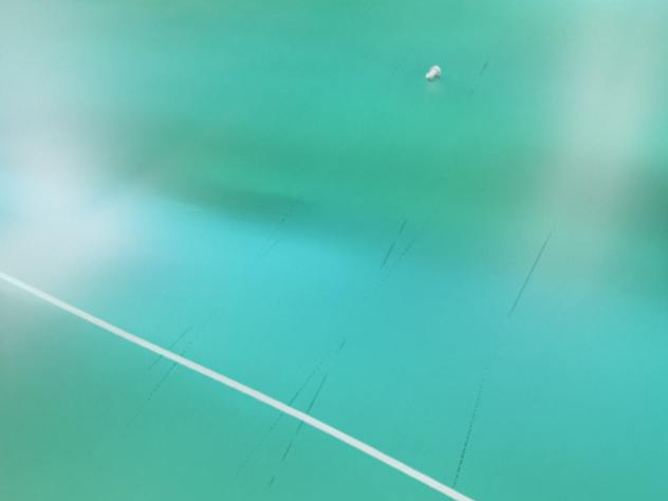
The spot at [63, 140] appears at a camera distance of nineteen centimetres.
Checking the spot at [49, 129] against the spot at [52, 218], the one with less depth is the spot at [52, 218].
In this image, the depth of the spot at [314, 113] is roughly twenty centimetres.
Of the spot at [31, 487] and the spot at [399, 145], the lower depth value goes to the spot at [31, 487].
distance from the spot at [52, 218] to the spot at [399, 145] is roughly eight centimetres
